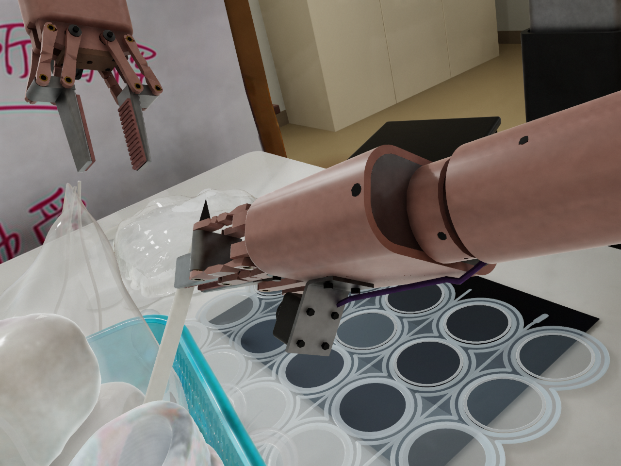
How wide is the translucent ring sheet near 515,405, so I know how far to open the claw, in inches?
2.2 inches wide.
Tell me the distance between the camera and the translucent ring sheet near 515,405. In inches, please.
It's roughly 16.8 inches from the lens.
What's the distance from my viewpoint to the white stick near 173,330, in inches?
Somewhere near 15.6 inches.
